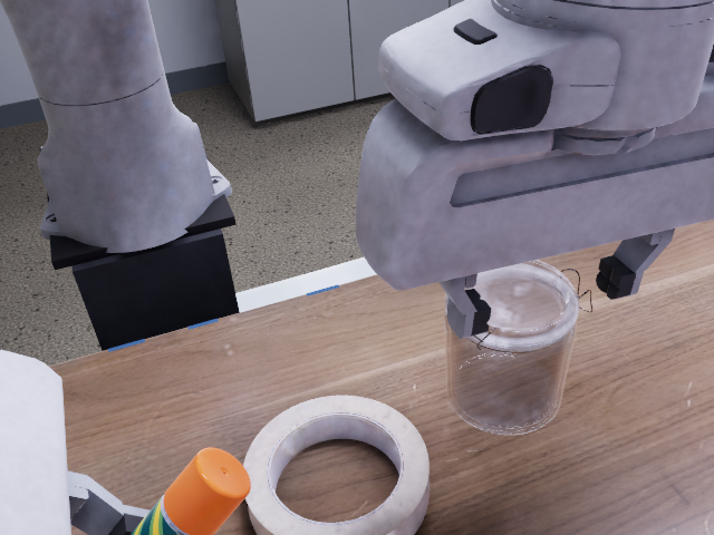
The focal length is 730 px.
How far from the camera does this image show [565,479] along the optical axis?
45.5 centimetres

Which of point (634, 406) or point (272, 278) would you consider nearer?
point (634, 406)

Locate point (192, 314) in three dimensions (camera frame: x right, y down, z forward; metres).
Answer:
(-0.167, 0.048, 0.741)

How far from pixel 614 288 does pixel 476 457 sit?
152mm

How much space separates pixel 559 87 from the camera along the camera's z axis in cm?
26.6

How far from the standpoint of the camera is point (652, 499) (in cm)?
44.0

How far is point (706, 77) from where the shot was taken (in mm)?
330

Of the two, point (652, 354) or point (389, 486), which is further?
point (652, 354)

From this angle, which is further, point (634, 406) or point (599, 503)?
point (634, 406)

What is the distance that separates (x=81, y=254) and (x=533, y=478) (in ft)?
1.46

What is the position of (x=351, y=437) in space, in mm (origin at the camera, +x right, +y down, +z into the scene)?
(-3, 114, 489)

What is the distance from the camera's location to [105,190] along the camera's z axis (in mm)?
651

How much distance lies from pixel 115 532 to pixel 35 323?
1.79 metres

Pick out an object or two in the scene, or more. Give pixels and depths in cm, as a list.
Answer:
- cream tape roll [414, 493]: 42.6 cm
- orange end cap [210, 495]: 28.4 cm

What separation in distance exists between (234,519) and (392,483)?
9.9 cm

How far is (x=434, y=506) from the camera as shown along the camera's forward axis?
44.6 cm

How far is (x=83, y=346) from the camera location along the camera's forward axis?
186.7cm

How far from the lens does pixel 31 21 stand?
56.8cm
